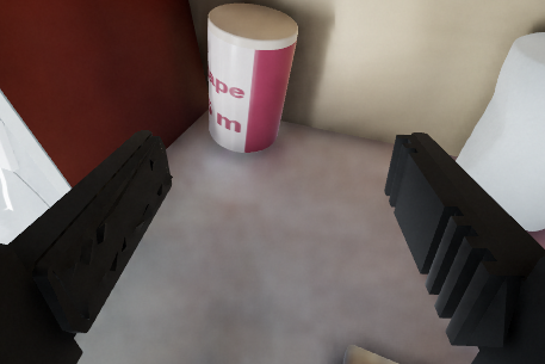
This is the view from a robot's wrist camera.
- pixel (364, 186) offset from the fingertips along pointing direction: 5.5 centimetres
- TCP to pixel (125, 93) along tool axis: 6.6 centimetres
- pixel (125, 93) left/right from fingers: 7.3 centimetres left
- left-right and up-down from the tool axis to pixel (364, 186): 3.9 centimetres right; 4.9 centimetres down
